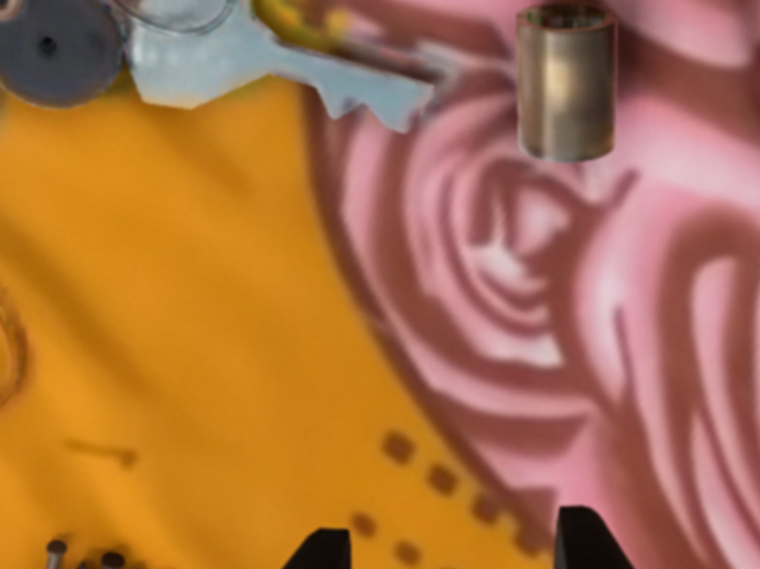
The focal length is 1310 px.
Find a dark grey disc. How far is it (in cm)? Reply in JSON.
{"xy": [53, 34], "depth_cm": 19.3}
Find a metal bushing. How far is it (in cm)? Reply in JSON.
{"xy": [549, 79], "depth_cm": 18.7}
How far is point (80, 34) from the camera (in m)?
0.193
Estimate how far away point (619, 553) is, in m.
0.099
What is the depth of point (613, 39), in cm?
18.8
